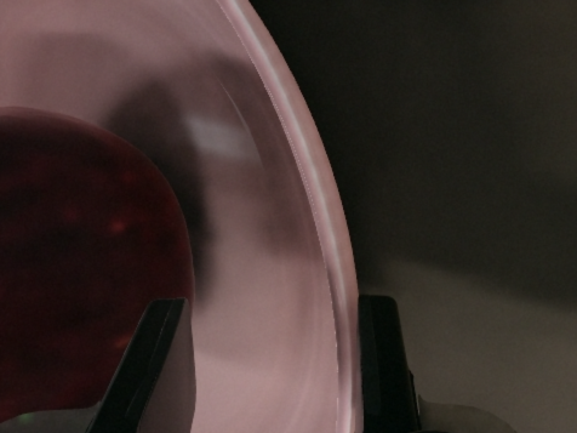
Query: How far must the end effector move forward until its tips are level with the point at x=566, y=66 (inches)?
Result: To be level with the point at x=566, y=66, the gripper must still advance 0.4 in.
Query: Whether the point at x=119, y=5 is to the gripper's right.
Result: No.
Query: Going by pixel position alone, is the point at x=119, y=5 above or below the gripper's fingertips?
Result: In the camera image, the point at x=119, y=5 is above the gripper's fingertips.
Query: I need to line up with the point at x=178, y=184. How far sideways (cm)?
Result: The off-center distance of the point at x=178, y=184 from the gripper centerline is 2.6 cm left.
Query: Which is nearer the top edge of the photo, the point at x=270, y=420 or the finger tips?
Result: The finger tips are closer to the top edge than the point at x=270, y=420.
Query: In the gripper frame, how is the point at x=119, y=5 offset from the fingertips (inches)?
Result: The hand-frame displacement from the fingertips to the point at x=119, y=5 is 1.6 in left, 2.2 in up and 2.5 in forward.
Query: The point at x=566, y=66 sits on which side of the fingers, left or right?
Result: With respect to the fingers, the point at x=566, y=66 is located on the right.
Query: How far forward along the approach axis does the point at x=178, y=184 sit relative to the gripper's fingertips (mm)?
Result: Along the gripper's pointing direction, the point at x=178, y=184 lies ahead of the fingertips by 54 mm.
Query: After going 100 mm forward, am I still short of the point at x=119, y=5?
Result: No.
